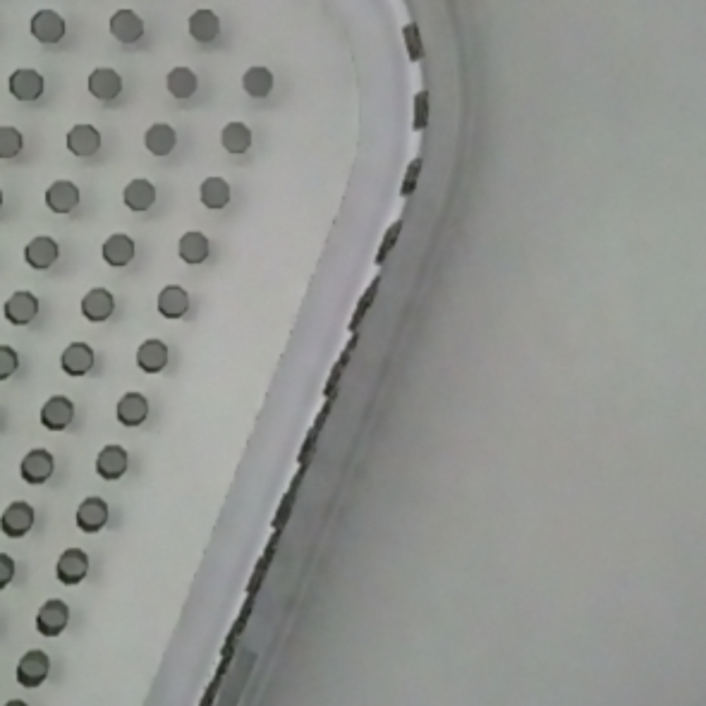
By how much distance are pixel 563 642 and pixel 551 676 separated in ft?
0.033

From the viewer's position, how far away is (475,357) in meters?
0.277

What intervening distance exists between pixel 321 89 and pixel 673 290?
13.9 cm

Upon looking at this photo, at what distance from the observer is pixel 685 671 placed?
0.977 ft

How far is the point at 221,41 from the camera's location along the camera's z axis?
17.4cm

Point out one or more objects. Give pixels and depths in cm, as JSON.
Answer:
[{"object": "white plastic basket", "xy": [345, 44], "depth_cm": 17.5}]

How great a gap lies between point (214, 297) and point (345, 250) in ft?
0.077

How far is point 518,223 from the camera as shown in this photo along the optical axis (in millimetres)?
272

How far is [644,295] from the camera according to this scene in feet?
0.913

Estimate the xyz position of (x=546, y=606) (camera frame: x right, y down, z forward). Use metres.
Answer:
(0.053, 0.069, 0.291)

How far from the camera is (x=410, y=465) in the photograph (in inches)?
11.03

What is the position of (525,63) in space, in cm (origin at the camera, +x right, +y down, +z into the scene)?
(4.4, -7.3, 26.5)

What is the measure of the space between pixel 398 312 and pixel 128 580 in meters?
0.109

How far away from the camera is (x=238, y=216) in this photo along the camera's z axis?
7.03 inches

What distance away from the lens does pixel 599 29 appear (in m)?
0.266
